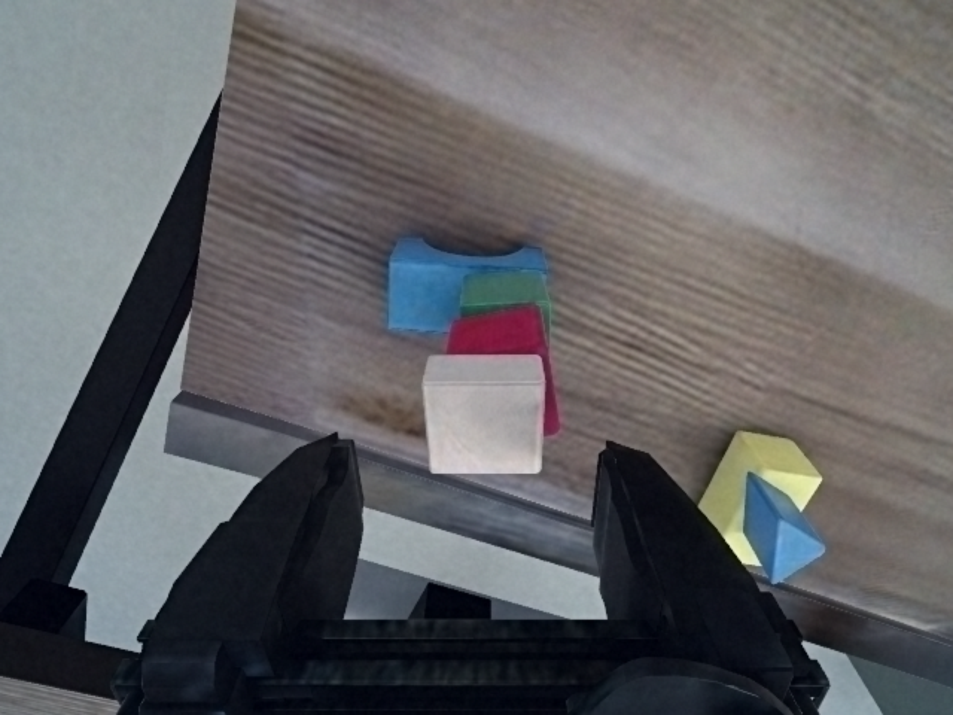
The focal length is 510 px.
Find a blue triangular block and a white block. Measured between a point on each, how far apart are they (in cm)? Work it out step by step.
Blue triangular block: at (778, 532), depth ≈ 20.7 cm
White block: at (462, 425), depth ≈ 13.1 cm
Offset across the image ≈ 13.6 cm
Depth offset = 20.7 - 13.1 = 7.6 cm
Distance = √(offset across the image² + depth offset²) = √(13.6² + 7.6²) = 15.6 cm
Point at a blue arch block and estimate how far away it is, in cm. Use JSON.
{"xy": [413, 292], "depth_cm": 19.4}
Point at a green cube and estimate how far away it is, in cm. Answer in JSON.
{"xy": [493, 285], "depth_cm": 17.7}
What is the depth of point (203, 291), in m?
0.228
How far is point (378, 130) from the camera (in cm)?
19.5
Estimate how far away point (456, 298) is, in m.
0.194
